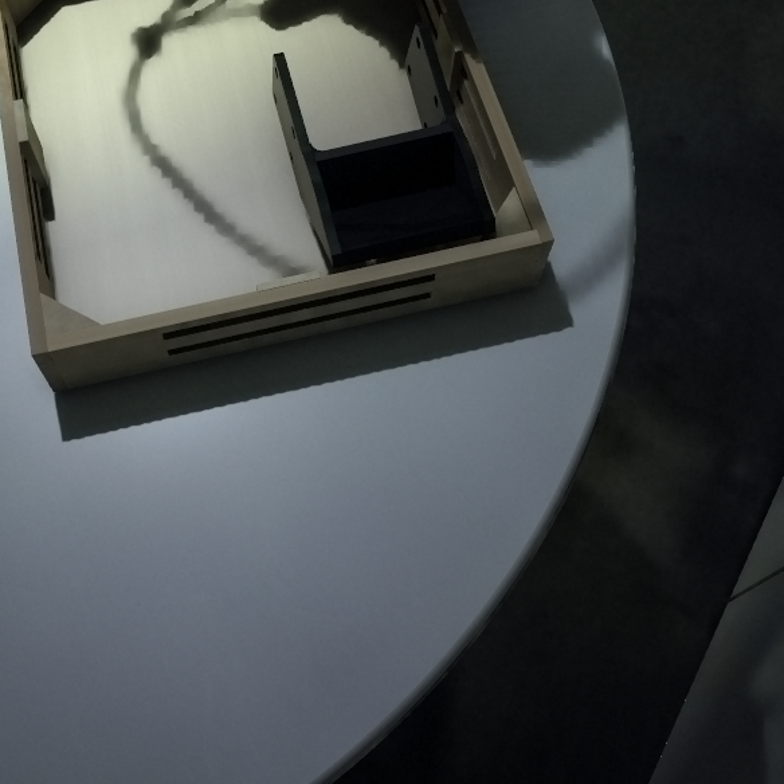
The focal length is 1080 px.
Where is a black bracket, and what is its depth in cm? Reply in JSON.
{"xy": [418, 181], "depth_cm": 61.9}
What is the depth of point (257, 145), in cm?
66.6
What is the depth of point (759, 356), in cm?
172.5
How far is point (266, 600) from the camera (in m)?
0.540
